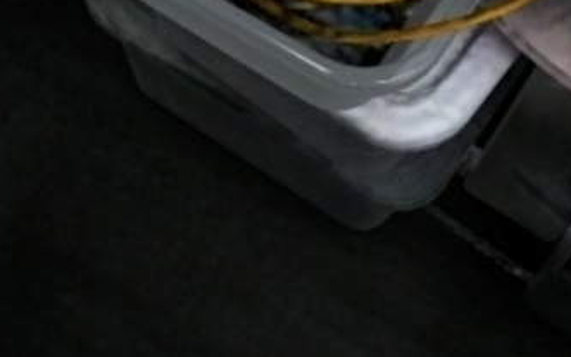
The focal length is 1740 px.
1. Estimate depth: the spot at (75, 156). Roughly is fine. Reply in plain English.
The spot at (75, 156) has a depth from the camera of 5 ft.
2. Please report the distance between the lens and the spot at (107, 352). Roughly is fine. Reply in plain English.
The spot at (107, 352) appears at a camera distance of 5 ft.
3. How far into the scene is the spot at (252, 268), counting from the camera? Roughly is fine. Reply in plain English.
From the look of it, the spot at (252, 268) is 5 ft from the camera.
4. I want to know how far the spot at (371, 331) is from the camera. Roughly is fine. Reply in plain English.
Along the camera's viewing axis, the spot at (371, 331) is 5 ft out.
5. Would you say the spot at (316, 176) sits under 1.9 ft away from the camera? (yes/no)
No
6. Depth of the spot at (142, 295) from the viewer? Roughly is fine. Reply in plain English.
The depth of the spot at (142, 295) is 5 ft.
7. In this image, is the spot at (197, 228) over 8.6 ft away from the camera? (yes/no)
No
